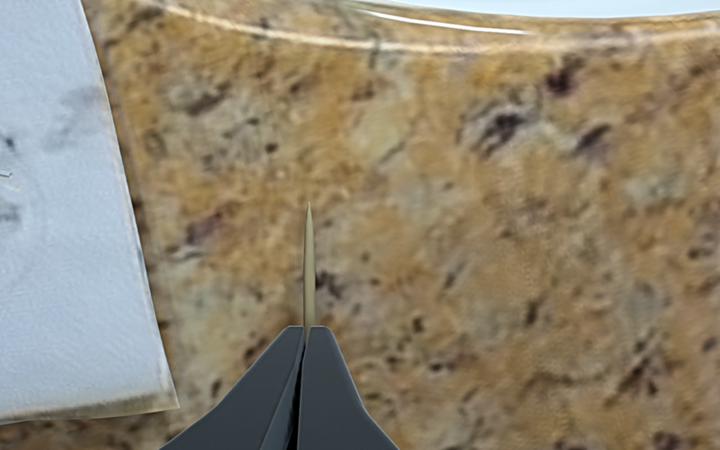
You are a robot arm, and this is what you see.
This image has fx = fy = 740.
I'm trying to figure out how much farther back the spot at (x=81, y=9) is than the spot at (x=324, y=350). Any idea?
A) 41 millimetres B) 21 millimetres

B

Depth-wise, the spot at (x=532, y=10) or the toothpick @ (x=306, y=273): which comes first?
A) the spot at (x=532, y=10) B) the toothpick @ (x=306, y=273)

B

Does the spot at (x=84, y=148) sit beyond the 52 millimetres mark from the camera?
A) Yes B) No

A

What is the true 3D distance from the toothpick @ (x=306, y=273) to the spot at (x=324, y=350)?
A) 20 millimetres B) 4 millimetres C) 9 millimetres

A

